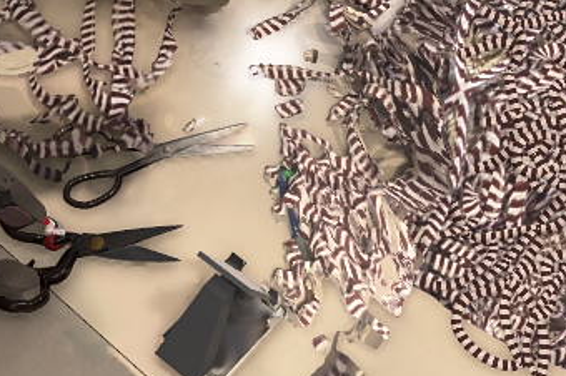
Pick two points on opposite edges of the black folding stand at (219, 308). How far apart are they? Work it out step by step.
Actual span ≈ 12.0 cm
Edges: (168, 365), (249, 276)
Span in pixels = √((249 - 168)² + (365 - 276)²) = 120 px
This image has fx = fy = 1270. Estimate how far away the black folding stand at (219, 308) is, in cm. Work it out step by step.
Distance from the camera = focal length × actual span / span in pixels = 1270 × 12.0 / 120 = 127.0 cm
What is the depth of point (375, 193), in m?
1.345
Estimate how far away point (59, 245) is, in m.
1.316
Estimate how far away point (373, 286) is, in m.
1.328
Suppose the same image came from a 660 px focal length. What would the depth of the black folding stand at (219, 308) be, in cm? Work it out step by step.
Distance from the camera = focal length × actual span / span in pixels = 660 × 12.0 / 120 = 66.0 cm
